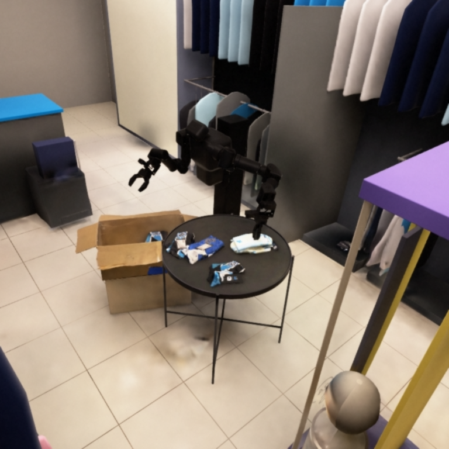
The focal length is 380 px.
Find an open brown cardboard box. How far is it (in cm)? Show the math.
Position in the image: (119, 232)
Edges: (135, 214), (139, 275)
Apparent size = √((139 - 135)² + (275 - 214)²) = 61 px
True size ≈ 46.7 cm
Depth = focal length · true size / apparent size = 380 · 46.7 / 61 = 290.9 cm
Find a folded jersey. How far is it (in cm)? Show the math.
Position in the image: (215, 277)
Edges: (208, 275), (245, 270)
Apparent size = √((245 - 208)² + (275 - 270)²) = 37 px
True size ≈ 21.6 cm
Depth = focal length · true size / apparent size = 380 · 21.6 / 37 = 221.8 cm
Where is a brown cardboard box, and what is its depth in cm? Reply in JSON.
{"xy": [145, 296], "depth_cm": 285.6}
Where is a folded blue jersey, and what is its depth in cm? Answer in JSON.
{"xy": [210, 242], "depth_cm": 235.4}
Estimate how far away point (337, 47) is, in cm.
277.0
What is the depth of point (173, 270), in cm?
216.7
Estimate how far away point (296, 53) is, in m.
2.623
